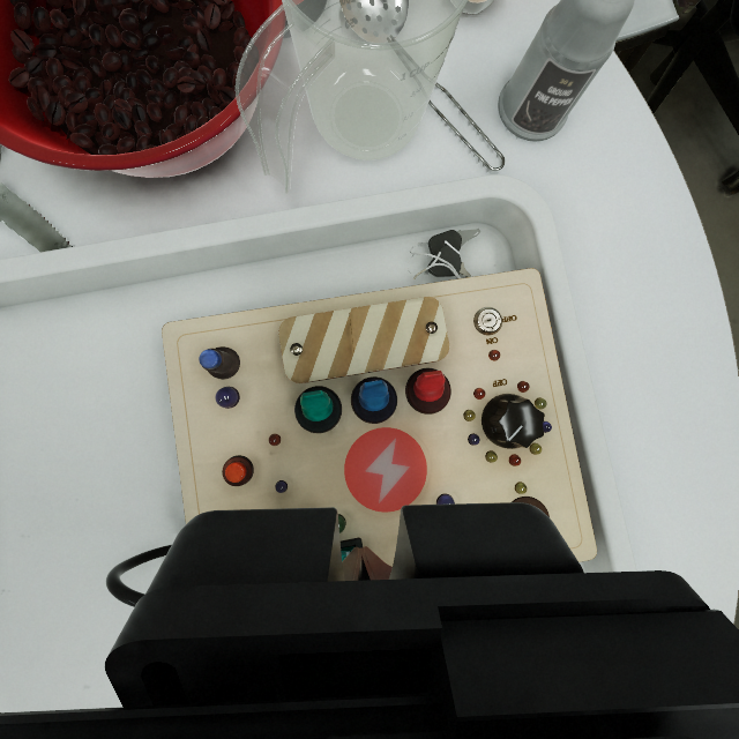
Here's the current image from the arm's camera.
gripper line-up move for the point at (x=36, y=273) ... 15.8 cm left; 10.1 cm up.
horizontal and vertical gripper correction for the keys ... 5.3 cm right; 11.1 cm up.
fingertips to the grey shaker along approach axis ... 11.4 cm.
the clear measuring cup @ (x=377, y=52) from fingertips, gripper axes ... 1.0 cm right; 18.6 cm up; 7.4 cm forward.
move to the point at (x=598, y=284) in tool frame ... 15.2 cm right; 8.7 cm up; 11.8 cm forward.
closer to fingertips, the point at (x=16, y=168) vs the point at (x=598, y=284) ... The point at (x=598, y=284).
